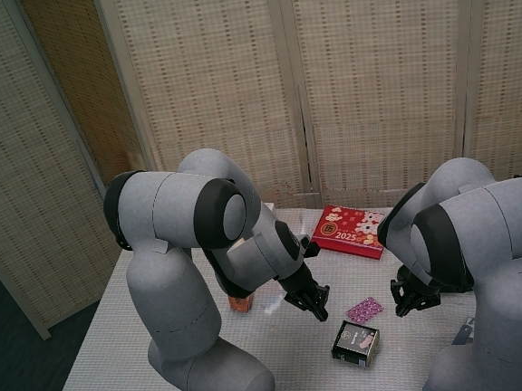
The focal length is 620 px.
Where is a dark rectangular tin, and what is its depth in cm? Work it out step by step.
Location: (354, 342)
Edge pixels: (335, 338), (374, 349)
Size in the image = √((374 - 335)² + (349 - 338)²) = 41 px
True size ≈ 10.0 cm
Depth = focal length × true size / size in the image = 620 × 10.0 / 41 = 151.2 cm
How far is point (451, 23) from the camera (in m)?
1.724
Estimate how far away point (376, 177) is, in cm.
207.8
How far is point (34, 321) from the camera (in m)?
2.530
